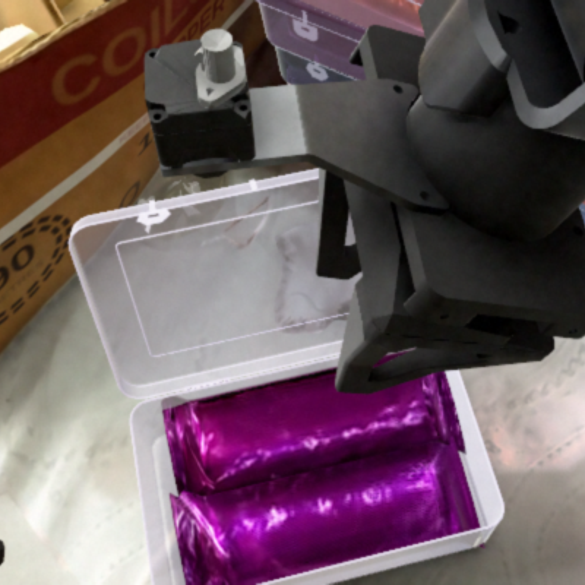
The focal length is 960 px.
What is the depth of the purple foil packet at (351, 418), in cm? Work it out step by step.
Actual size: about 13.9 cm
Edge pixels: (168, 448), (454, 402)
Size in pixels = sqrt((454 - 168)^2 + (448 - 402)^2) = 290 px
Depth = focal length * actual size / size in pixels = 960 * 13.9 / 290 = 46.0 cm
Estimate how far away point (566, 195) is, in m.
0.261
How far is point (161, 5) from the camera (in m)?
0.412
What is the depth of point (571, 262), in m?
0.283
